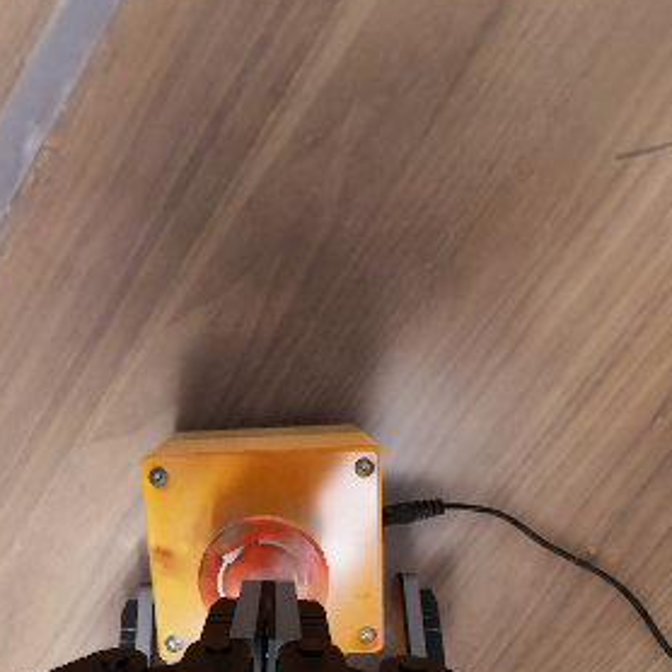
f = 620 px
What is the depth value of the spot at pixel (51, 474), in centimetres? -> 24.2
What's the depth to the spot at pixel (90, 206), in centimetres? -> 25.0
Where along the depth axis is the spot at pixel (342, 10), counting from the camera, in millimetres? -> 262
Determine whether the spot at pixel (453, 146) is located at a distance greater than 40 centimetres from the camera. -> nope
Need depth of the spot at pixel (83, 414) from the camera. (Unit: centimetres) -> 24.5
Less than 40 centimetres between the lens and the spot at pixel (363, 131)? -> yep
